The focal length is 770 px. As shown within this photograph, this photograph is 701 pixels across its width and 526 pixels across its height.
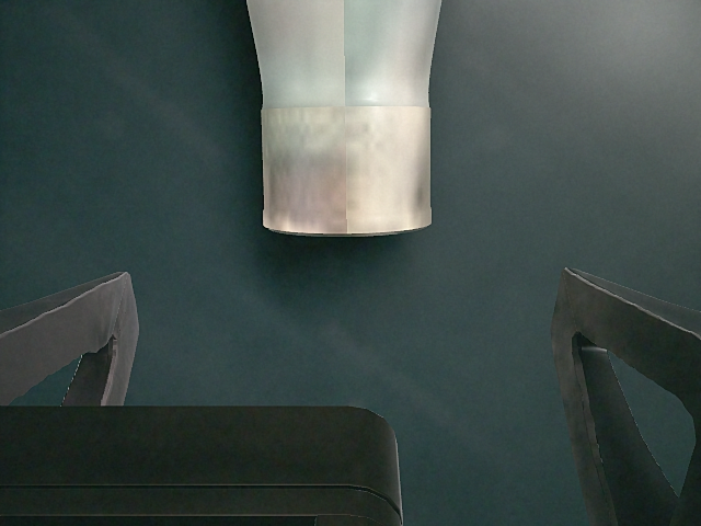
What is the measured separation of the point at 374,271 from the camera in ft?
0.853

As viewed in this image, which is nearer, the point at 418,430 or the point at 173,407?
the point at 173,407

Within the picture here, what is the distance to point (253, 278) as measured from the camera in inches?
10.22

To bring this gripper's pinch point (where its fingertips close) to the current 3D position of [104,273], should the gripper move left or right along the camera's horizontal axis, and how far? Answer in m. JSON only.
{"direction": "left", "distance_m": 0.081}

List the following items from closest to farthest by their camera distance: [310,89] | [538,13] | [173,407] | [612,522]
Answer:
[173,407] → [612,522] → [310,89] → [538,13]

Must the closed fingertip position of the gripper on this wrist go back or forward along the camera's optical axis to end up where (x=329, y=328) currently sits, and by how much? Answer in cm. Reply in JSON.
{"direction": "forward", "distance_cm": 10.7}

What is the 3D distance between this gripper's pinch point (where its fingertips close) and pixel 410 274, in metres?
0.108

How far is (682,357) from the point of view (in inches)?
3.91

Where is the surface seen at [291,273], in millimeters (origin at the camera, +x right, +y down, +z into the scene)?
(-20, 4, 260)

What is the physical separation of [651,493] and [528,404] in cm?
13.9

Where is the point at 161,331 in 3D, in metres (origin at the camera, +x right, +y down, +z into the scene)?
(-0.064, 0.023, 0.261)

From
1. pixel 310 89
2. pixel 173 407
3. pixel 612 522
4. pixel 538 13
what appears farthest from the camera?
pixel 538 13

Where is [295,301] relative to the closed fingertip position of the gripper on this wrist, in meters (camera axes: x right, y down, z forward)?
(-0.017, 0.005, 0.106)

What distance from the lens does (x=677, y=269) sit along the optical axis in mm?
262

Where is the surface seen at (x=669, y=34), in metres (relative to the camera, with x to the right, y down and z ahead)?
(0.105, -0.075, 0.254)

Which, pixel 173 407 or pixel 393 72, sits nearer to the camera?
pixel 173 407

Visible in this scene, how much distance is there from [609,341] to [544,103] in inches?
5.83

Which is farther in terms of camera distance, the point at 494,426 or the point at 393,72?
the point at 494,426

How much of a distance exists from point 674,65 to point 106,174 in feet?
0.628

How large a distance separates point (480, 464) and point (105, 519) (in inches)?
8.63

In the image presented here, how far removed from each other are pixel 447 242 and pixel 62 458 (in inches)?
7.91

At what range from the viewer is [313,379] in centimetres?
26.3

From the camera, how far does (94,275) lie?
259 mm

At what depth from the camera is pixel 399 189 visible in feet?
0.694

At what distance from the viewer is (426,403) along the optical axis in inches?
10.41

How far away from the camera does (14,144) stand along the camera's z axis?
0.254 m
